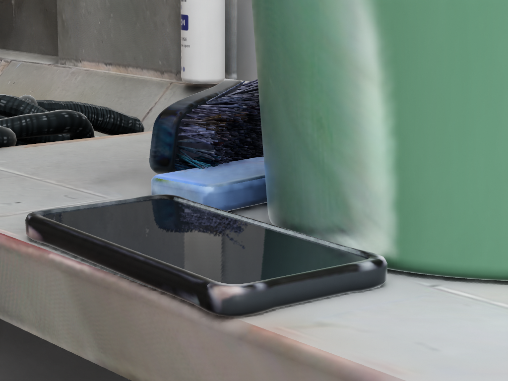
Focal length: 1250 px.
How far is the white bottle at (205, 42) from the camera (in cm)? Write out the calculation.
Actual size ≈ 4.5 cm
Opposite edges: (181, 42), (225, 42)
Size in pixels = 225 - 181 = 44 px
Depth = focal length * actual size / size in pixels = 1250 * 4.5 / 44 = 127.8 cm
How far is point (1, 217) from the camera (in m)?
0.678
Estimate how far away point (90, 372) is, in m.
0.833
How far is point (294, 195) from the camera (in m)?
0.595
